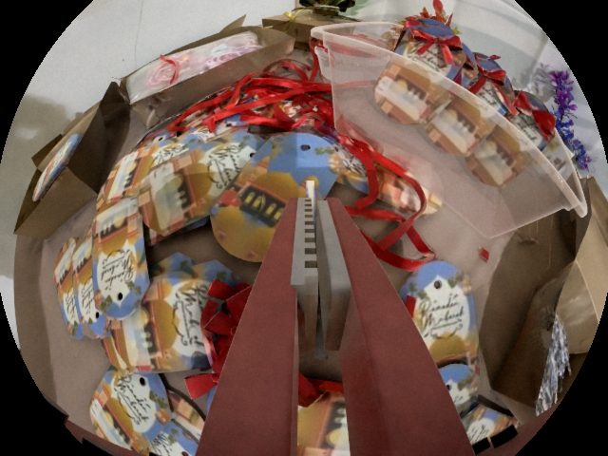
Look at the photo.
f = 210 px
The camera sees point (286, 2) at a depth of 34.3 centimeters.
A string stretched from the gift tag at (194, 170) to the clear plastic container at (504, 180) would measure 19.1 centimeters.
The scene depth at the gift tag at (194, 170) is 13.1 centimeters.
